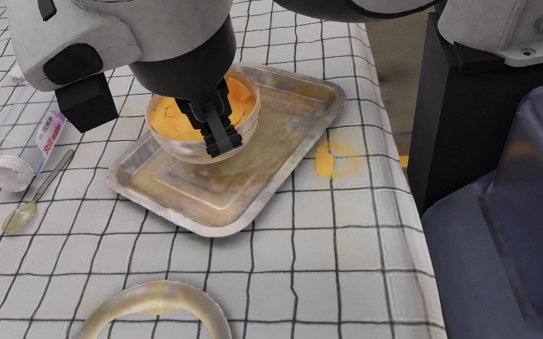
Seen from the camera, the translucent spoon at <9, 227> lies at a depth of 47.6 centimeters.
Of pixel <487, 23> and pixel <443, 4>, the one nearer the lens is pixel <487, 23>.
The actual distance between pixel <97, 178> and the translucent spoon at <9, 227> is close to 10.3 centimeters.
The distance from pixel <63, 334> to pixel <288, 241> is 21.3 centimeters.
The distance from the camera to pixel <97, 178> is 51.9 centimeters.
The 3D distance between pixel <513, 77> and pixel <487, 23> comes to 8.3 centimeters.
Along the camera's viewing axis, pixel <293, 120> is 54.7 centimeters out.
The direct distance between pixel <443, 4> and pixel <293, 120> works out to 30.1 centimeters.
